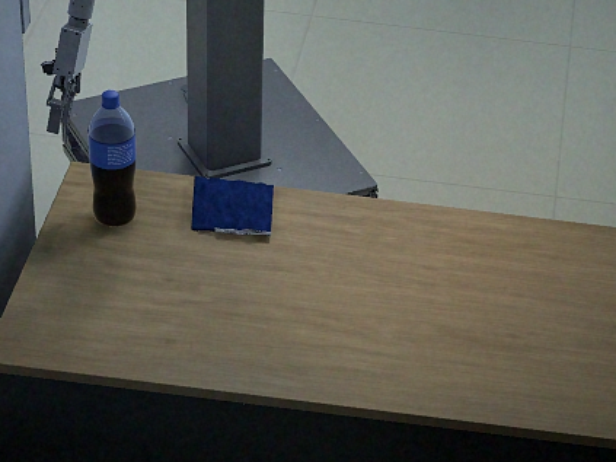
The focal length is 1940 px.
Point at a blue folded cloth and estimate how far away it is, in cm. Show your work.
Pixel: (241, 198)
Endpoints: (192, 203), (272, 209)
Span in pixels = √((272 - 192)² + (209 - 203)²) = 80 px
Real span ≈ 15.3 cm
Depth = focal length × real span / span in pixels = 1940 × 15.3 / 80 = 371.0 cm
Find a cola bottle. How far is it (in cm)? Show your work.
Pixel: (104, 143)
Endpoints: (90, 167), (135, 166)
Span in pixels = √((135 - 90)² + (167 - 166)²) = 45 px
Real span ≈ 8.2 cm
Depth = focal length × real span / span in pixels = 1940 × 8.2 / 45 = 353.5 cm
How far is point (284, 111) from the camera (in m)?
4.800
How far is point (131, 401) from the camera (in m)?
3.383
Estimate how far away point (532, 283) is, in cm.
363.7
